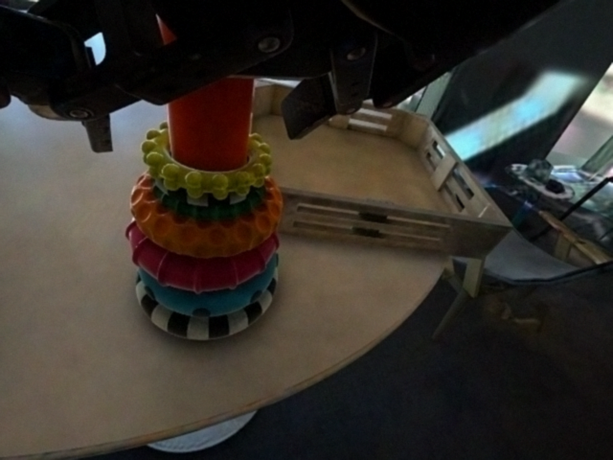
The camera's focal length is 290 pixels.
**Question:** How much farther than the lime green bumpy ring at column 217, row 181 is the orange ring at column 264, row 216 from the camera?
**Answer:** 3.3 cm more distance.

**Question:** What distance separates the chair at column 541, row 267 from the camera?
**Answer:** About 135.5 cm from the camera.

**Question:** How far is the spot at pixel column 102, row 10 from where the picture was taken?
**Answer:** 6.8 cm or so.

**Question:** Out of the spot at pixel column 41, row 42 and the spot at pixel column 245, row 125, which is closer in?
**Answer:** Going with the spot at pixel column 41, row 42.

